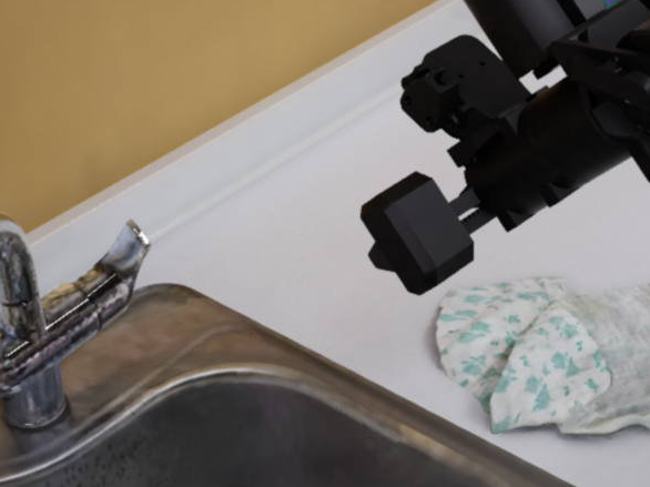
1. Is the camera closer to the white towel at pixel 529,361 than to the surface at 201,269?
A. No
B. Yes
B
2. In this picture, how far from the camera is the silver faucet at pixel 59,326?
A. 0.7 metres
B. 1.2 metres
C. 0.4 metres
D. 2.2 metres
B
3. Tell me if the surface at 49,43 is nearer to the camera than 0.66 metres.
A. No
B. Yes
A
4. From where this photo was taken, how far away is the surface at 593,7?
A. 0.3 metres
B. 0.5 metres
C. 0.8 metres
C
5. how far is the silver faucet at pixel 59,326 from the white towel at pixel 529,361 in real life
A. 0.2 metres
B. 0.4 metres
B
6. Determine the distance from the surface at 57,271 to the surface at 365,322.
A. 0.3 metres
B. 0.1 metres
A
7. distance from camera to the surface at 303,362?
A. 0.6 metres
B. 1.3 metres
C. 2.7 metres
B
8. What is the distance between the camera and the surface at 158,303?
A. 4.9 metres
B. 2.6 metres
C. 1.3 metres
C
